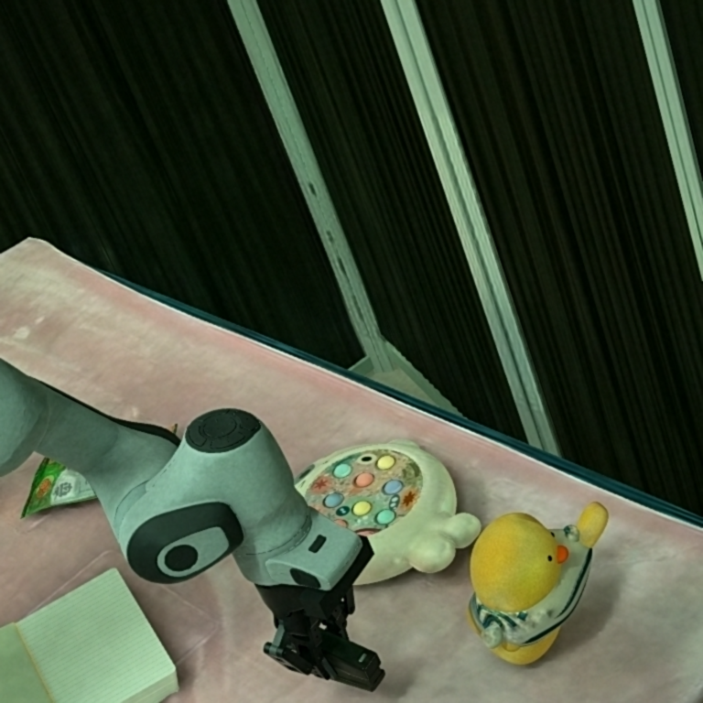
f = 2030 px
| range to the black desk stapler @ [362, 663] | 2.07m |
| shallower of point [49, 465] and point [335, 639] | point [335, 639] |
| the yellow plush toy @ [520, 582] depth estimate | 2.04m |
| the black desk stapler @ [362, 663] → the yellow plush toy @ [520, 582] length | 0.18m |
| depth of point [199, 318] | 2.77m |
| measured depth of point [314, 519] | 1.99m |
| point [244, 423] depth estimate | 1.91m |
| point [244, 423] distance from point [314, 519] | 0.14m |
